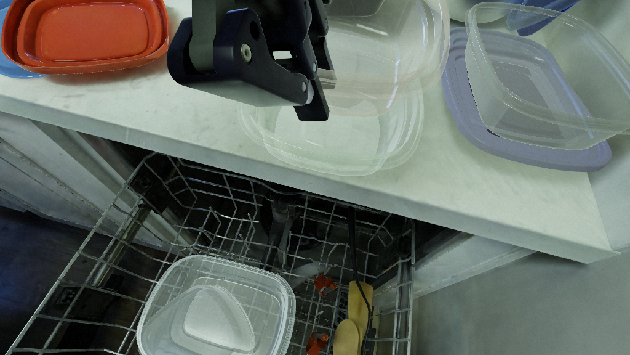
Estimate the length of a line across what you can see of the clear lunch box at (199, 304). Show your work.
Actual size ≈ 22.4 cm
Opposite edges: (145, 304), (295, 304)
Apparent size = 295 - 145 = 150 px
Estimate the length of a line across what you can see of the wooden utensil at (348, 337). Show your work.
Actual size ≈ 4.6 cm
Opposite edges: (334, 337), (358, 337)
Apparent size = 358 - 334 = 24 px
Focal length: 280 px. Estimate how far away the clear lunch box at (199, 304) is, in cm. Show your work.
Distance = focal length × actual size / apparent size = 280 × 22.4 / 150 = 41.8 cm
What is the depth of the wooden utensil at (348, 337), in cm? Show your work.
Distance = focal length × actual size / apparent size = 280 × 4.6 / 24 = 53.7 cm
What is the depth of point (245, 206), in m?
1.094
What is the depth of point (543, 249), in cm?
29.4
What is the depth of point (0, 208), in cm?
115.7
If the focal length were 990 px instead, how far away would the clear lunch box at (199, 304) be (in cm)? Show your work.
Distance = focal length × actual size / apparent size = 990 × 22.4 / 150 = 147.8 cm
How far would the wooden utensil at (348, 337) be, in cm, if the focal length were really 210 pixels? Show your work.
Distance = focal length × actual size / apparent size = 210 × 4.6 / 24 = 40.2 cm
